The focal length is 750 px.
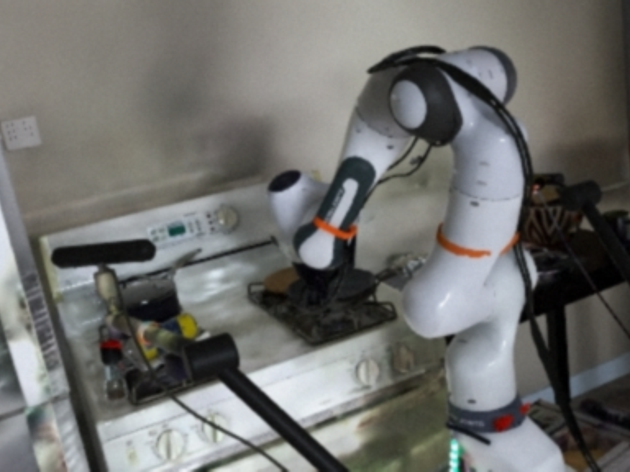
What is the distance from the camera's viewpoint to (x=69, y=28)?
1970mm

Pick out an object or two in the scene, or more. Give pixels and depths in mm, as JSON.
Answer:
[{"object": "burner knob", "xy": [169, 440], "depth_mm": 1418}]

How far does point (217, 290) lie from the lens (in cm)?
203.0

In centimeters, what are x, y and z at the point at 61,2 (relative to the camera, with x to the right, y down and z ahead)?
(-65.5, -60.5, 195.0)

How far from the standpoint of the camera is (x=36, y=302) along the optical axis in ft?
4.00

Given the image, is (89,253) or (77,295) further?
(77,295)

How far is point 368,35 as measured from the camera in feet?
7.66

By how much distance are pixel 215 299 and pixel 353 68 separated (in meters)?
0.86

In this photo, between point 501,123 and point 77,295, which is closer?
point 501,123

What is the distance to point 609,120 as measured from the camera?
2823 millimetres

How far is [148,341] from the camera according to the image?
1.03 meters

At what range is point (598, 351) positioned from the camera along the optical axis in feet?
9.88

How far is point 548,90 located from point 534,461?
1799 mm

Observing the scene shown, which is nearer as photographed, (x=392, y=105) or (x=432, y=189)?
(x=392, y=105)

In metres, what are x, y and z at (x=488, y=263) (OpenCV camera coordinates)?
(0.260, 0.041, 1.120)

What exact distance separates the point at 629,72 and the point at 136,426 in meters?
2.27

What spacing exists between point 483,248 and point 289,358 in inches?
23.71

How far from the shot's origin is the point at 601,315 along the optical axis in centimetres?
298.4
